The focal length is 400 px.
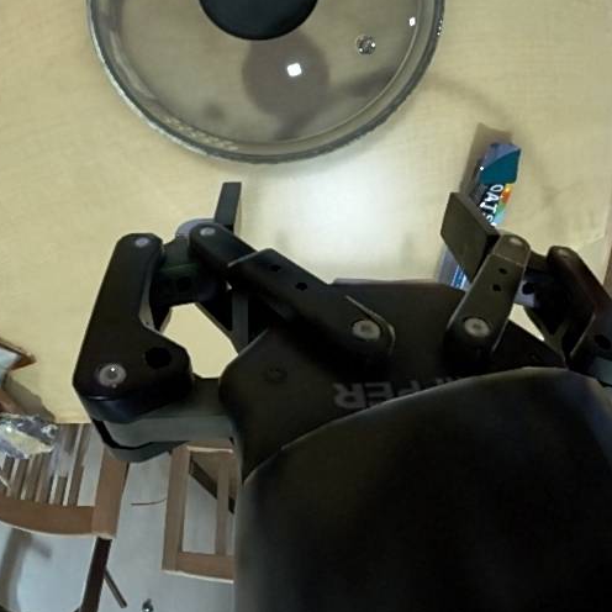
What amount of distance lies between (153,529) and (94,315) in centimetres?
185.0

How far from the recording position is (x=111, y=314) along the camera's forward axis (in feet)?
0.268

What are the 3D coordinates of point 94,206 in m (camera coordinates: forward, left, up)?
(0.271, 0.164, 0.073)

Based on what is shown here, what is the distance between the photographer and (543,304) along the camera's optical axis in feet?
0.413

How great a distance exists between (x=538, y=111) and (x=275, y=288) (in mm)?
274

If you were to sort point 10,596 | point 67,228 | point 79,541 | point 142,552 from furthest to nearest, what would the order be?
point 142,552 > point 79,541 > point 10,596 > point 67,228

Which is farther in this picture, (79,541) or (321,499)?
(79,541)

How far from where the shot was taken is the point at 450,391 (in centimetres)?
4.6

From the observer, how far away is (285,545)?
0.043 meters

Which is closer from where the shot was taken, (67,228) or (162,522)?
(67,228)

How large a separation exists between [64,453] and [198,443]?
0.324 metres

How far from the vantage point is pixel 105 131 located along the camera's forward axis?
0.233 metres

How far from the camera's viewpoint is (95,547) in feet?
2.648

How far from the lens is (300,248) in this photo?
1.003 feet

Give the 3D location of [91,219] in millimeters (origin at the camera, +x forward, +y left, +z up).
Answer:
(277, 170, 65)

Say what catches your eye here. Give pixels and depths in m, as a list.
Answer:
- chair (198, 565): 0.720 m

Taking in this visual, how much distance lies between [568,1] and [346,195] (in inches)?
9.13

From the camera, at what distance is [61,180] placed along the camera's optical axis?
254 mm
